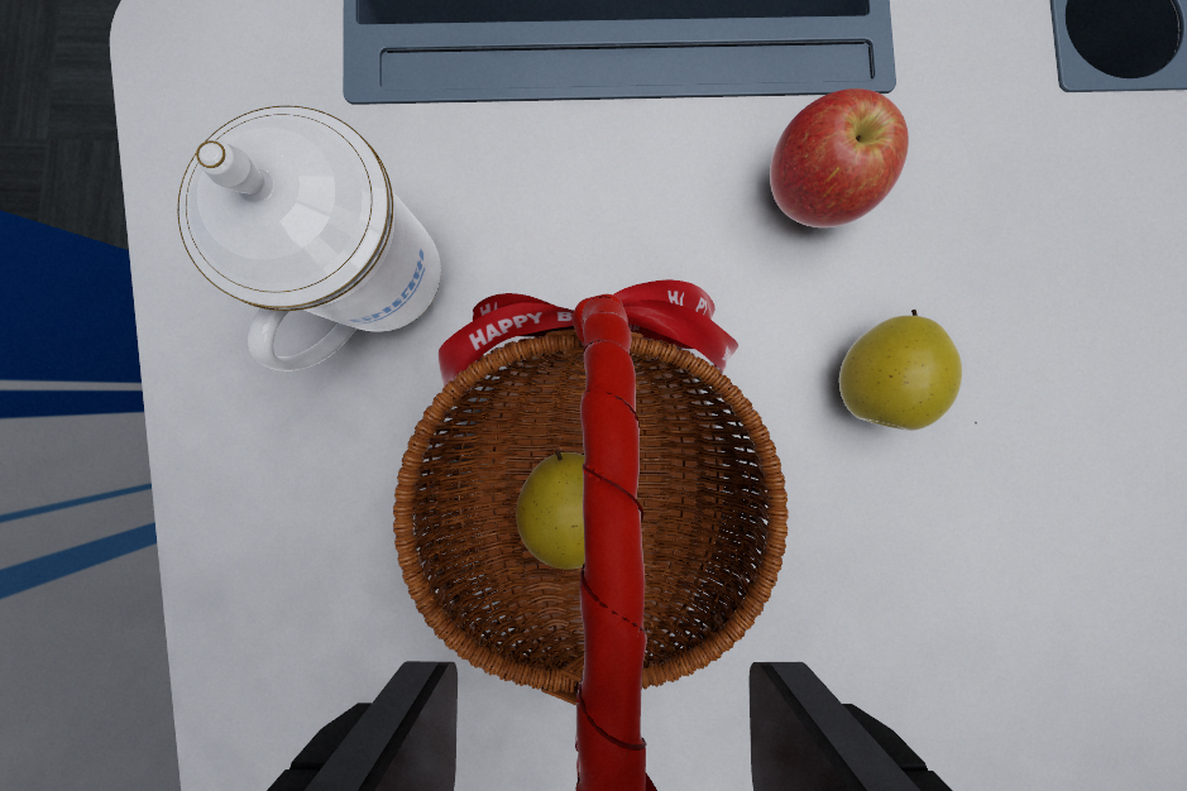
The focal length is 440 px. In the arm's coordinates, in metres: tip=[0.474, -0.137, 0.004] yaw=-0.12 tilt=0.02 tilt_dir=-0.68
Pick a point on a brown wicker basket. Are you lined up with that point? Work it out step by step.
Brown wicker basket: pixel (642, 410)
Spot straight below the gripper: (602, 727)
Error right in the image ≈ 0.035 m
Error up in the image ≈ 0.047 m
Image right, in the arm's axes = (cos(yaw), sin(yaw)) = (cos(-0.12), sin(-0.12)) = (0.993, -0.120)
Image up, in the arm's axes = (-sin(yaw), cos(yaw)) = (0.120, 0.993)
Move = error right × image right + error up × image up = 0.035 × (0.993, -0.120) + 0.047 × (0.120, 0.993) = (0.040, 0.042) m
New position = tip + move = (0.474, -0.137) + (0.040, 0.042) = (0.514, -0.095) m
Distance to move = √(0.040² + 0.042²) = 0.058 m
Lined up (within 0.02 m)? 0.058 ≥ 0.02, so no
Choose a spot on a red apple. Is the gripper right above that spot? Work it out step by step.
Red apple: pixel (850, 181)
Spot straight below the gripper: (602, 727)
Error right in the image ≈ 0.141 m
Error up in the image ≈ 0.170 m
Image right, in the arm's axes = (cos(yaw), sin(yaw)) = (cos(-0.12), sin(-0.12)) = (0.993, -0.120)
Image up, in the arm's axes = (-sin(yaw), cos(yaw)) = (0.120, 0.993)
Move = error right × image right + error up × image up = 0.141 × (0.993, -0.120) + 0.170 × (0.120, 0.993) = (0.160, 0.152) m
New position = tip + move = (0.474, -0.137) + (0.160, 0.152) = (0.634, 0.015) m
Distance to move = √(0.160² + 0.152²) = 0.221 m
Lined up (within 0.02 m)? 0.221 ≥ 0.02, so no
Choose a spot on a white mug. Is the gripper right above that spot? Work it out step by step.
White mug: pixel (400, 277)
Spot straight below the gripper: (602, 727)
Error right in the image ≈ -0.099 m
Error up in the image ≈ 0.116 m
Image right, in the arm's axes = (cos(yaw), sin(yaw)) = (cos(-0.12), sin(-0.12)) = (0.993, -0.120)
Image up, in the arm's axes = (-sin(yaw), cos(yaw)) = (0.120, 0.993)
Move = error right × image right + error up × image up = -0.099 × (0.993, -0.120) + 0.116 × (0.120, 0.993) = (-0.084, 0.127) m
New position = tip + move = (0.474, -0.137) + (-0.084, 0.127) = (0.390, -0.010) m
Distance to move = √((-0.084)² + 0.127²) = 0.152 m
Lined up (within 0.02 m)? 0.152 ≥ 0.02, so no
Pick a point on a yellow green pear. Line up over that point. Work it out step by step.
Yellow green pear: pixel (898, 373)
Spot straight below the gripper: (602, 727)
Error right in the image ≈ 0.170 m
Error up in the image ≈ 0.068 m
Image right, in the arm's axes = (cos(yaw), sin(yaw)) = (cos(-0.12), sin(-0.12)) = (0.993, -0.120)
Image up, in the arm's axes = (-sin(yaw), cos(yaw)) = (0.120, 0.993)
Move = error right × image right + error up × image up = 0.170 × (0.993, -0.120) + 0.068 × (0.120, 0.993) = (0.177, 0.047) m
New position = tip + move = (0.474, -0.137) + (0.177, 0.047) = (0.651, -0.090) m
Distance to move = √(0.177² + 0.047²) = 0.183 m
Lined up already (within 0.02 m)? 0.183 ≥ 0.02, so no
